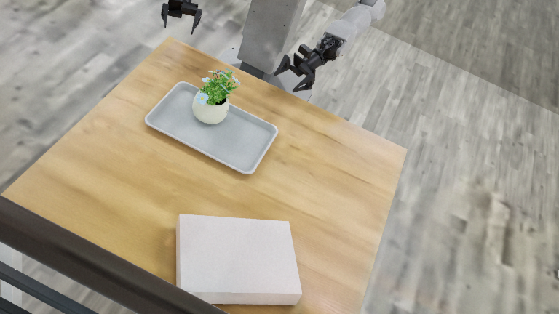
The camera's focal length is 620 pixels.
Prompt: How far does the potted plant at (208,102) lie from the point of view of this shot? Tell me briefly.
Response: About 1.99 meters from the camera.

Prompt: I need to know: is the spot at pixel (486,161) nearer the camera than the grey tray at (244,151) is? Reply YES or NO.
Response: NO

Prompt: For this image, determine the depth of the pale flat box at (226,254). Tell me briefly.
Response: 1.65 meters, roughly.

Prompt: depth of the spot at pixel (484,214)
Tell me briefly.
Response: Maybe 3.34 meters.

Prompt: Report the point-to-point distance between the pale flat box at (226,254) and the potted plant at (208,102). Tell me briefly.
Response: Approximately 0.56 meters.

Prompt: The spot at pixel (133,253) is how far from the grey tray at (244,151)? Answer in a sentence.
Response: I'd say 0.54 meters.

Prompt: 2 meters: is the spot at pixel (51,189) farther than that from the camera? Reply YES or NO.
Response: NO

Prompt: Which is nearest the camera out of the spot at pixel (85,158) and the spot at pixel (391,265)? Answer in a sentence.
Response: It looks like the spot at pixel (85,158) is nearer.

